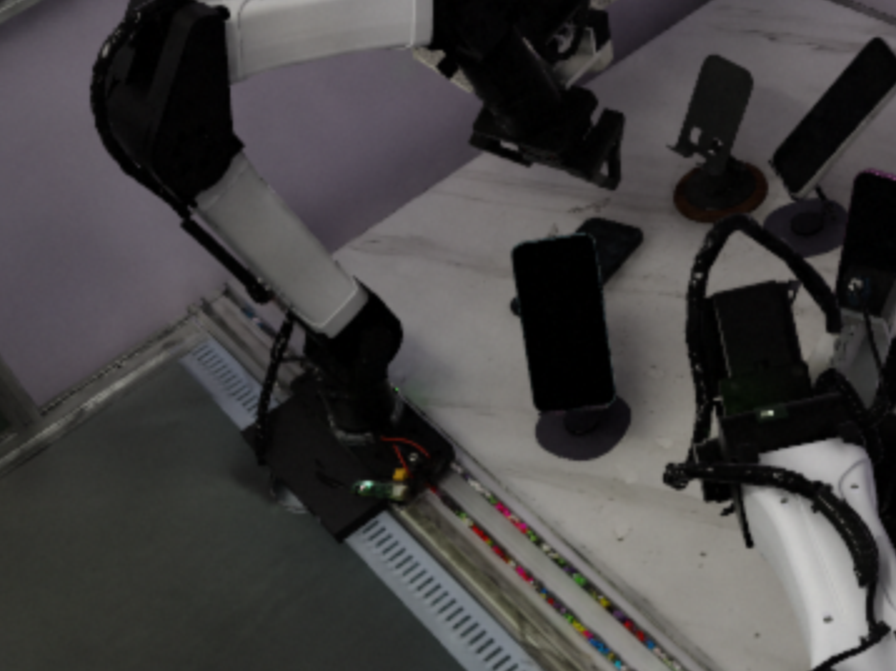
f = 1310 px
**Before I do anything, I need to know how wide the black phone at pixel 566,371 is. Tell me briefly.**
Looks like 69 mm.

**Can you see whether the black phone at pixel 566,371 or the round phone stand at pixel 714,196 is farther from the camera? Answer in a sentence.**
The round phone stand is further.

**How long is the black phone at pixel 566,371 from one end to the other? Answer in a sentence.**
It measures roughly 146 mm.

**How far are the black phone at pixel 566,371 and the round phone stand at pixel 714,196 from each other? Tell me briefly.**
Close to 327 mm.

